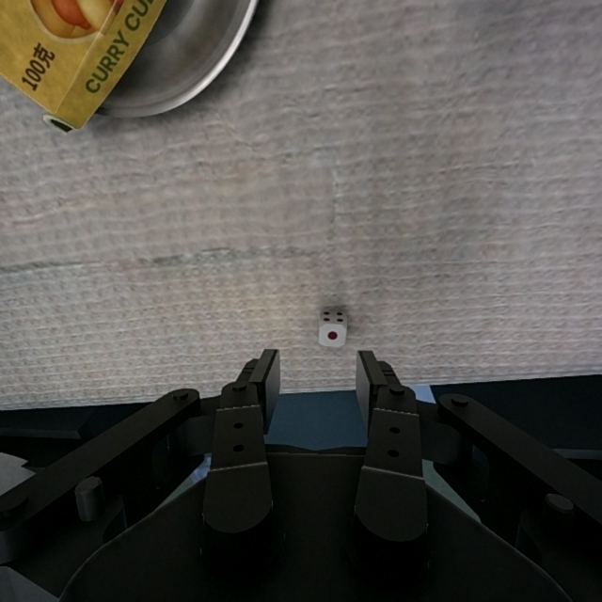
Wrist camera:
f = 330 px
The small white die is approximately 1.6 cm in width.
